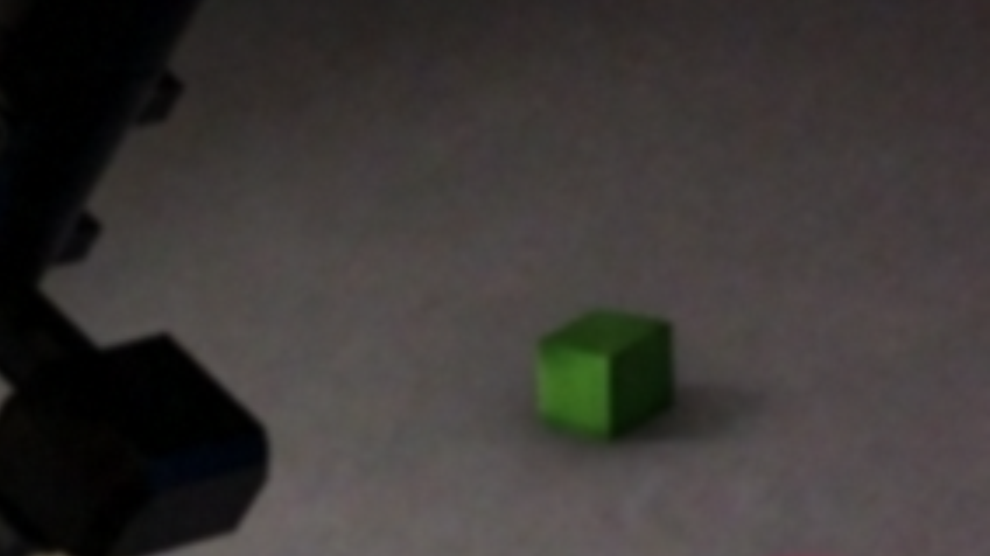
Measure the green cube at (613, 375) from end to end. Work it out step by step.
Physical size ≈ 3.9 cm
Edges: (539, 375), (674, 375)
Apparent size = 674 − 539 = 135 px
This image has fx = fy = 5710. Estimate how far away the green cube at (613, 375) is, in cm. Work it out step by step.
Depth = focal length × physical size / apparent size = 5710 × 3.9 / 135 = 165.0 cm
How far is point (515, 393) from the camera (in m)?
1.628
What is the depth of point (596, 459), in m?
1.581
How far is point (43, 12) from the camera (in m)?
1.226
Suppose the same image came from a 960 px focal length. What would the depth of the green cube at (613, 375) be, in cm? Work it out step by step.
Depth = focal length × physical size / apparent size = 960 × 3.9 / 135 = 27.7 cm
